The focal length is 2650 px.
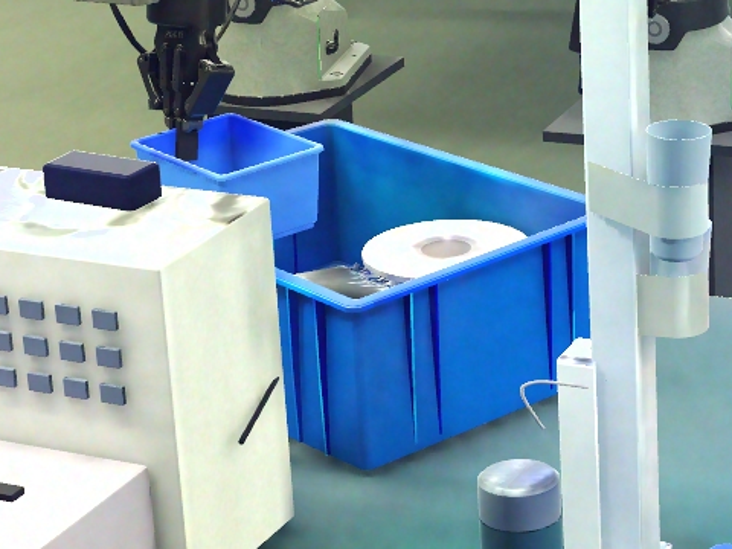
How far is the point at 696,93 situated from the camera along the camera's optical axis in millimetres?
2868

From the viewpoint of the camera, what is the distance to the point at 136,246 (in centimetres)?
209.4

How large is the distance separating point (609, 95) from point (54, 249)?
1.496ft

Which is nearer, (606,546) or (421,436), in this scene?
(606,546)

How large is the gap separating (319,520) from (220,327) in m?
0.25

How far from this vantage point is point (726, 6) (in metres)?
2.88

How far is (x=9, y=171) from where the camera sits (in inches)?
90.17

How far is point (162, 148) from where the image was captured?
2.46 metres

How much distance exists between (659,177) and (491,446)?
51.9 centimetres

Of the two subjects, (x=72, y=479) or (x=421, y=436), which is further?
(x=421, y=436)

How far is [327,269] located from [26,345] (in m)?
0.74

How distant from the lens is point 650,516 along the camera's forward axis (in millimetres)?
2148

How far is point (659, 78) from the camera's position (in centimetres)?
286.6

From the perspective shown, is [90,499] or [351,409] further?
[351,409]

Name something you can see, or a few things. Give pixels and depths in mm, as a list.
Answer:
- dark power adapter (130, 176): 2166 mm

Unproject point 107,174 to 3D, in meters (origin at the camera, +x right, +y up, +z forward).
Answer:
(-0.212, 0.082, 2.174)

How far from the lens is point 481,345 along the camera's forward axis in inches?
95.83

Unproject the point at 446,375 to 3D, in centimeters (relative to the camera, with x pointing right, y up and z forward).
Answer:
(7.3, -9.2, 241.4)
